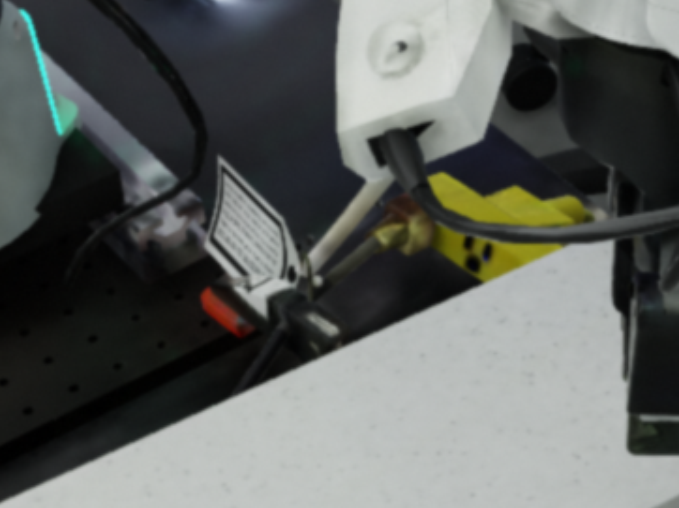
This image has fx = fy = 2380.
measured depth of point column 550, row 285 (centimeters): 104.3
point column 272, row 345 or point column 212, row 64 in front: point column 272, row 345
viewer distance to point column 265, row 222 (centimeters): 119.8
